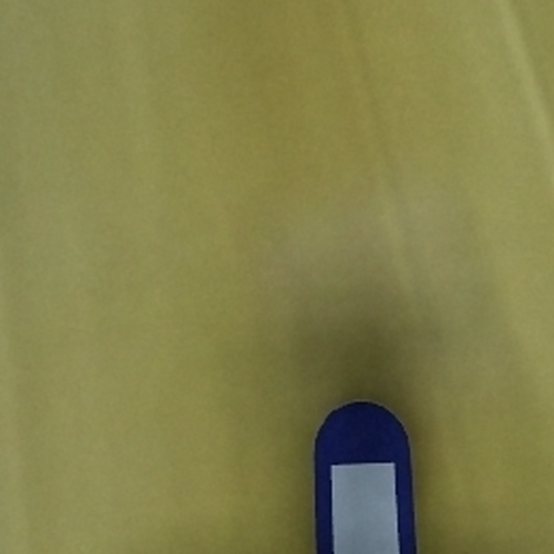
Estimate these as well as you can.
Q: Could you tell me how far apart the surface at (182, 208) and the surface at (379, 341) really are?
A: That's roughly 2.5 inches.
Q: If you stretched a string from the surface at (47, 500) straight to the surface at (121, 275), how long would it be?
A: About 2.2 inches, straight-line.
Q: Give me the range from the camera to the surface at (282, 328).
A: Looks like 5.5 inches.
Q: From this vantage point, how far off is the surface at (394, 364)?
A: Depth: 5.2 inches.
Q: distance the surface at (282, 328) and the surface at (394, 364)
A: Approximately 1.2 inches.
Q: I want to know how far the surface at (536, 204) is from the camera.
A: Roughly 5.1 inches.
